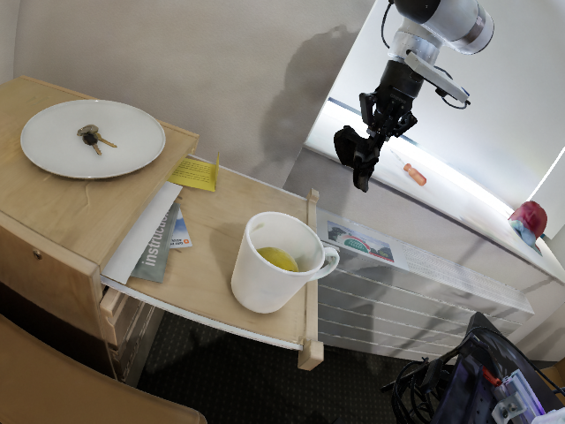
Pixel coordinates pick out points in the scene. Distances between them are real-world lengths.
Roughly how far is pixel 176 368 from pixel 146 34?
0.99 meters

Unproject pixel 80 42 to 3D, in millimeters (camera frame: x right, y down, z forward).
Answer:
(-520, -436, 536)

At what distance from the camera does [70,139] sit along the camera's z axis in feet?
1.26

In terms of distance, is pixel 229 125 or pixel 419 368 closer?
pixel 419 368

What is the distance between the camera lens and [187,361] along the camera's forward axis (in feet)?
2.89

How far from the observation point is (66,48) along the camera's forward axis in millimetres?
541

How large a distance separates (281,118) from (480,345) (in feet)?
1.96

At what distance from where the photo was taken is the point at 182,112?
25.56 inches

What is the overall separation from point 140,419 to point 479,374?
0.46 m

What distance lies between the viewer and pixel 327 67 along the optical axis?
569 mm

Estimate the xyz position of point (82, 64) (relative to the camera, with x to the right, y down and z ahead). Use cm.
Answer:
(-52.4, -38.8, 57.1)

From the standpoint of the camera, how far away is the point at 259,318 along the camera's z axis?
0.35 metres

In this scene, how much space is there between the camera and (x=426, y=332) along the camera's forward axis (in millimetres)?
904

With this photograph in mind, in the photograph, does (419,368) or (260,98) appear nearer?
(419,368)

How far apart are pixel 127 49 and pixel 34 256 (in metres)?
0.54

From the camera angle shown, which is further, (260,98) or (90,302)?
(260,98)

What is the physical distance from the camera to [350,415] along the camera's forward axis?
0.93 metres
